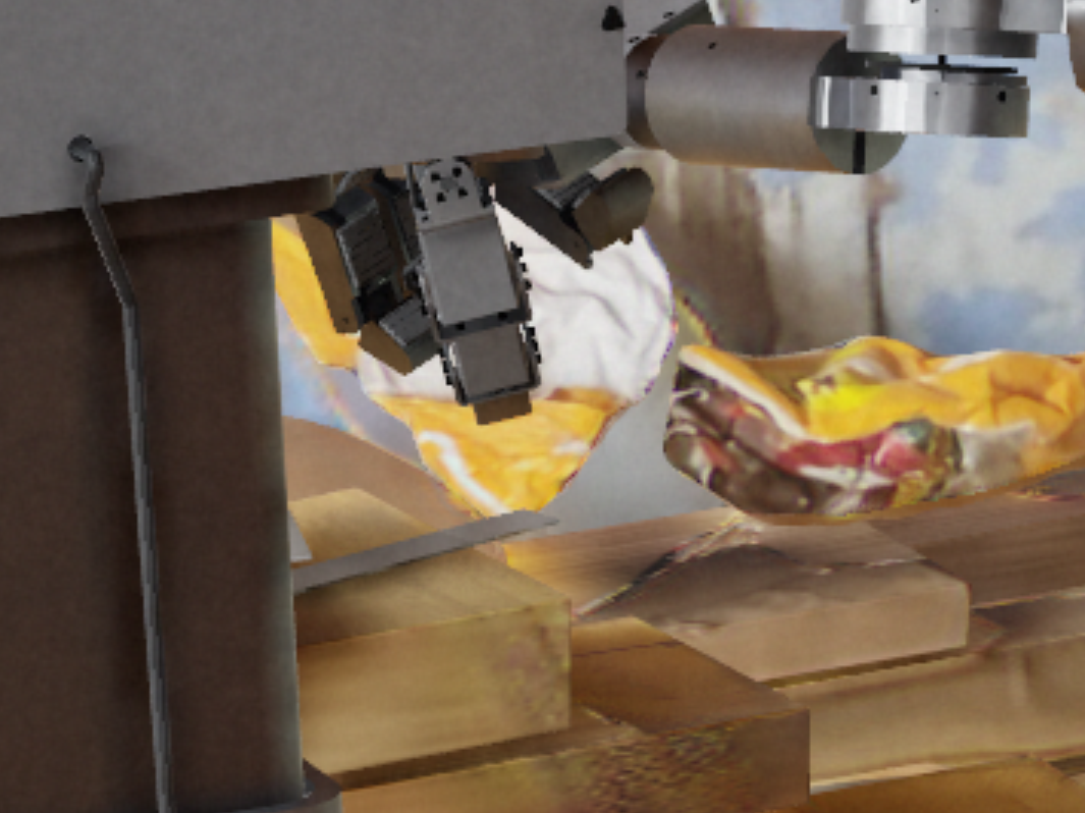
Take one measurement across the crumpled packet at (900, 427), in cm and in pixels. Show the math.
True span ≈ 9.3 cm
Edges: (894, 339), (906, 515)
Apparent span = √((906 - 894)² + (515 - 339)²) = 176 px
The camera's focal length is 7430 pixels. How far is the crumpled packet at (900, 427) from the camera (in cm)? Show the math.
Distance = focal length × true span / apparent span = 7430 × 9.3 / 176 = 392.6 cm
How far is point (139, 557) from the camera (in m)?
2.125
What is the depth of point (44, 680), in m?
2.121
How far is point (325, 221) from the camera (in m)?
2.799
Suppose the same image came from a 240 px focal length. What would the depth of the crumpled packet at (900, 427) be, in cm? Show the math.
Distance = focal length × true span / apparent span = 240 × 9.3 / 176 = 12.7 cm
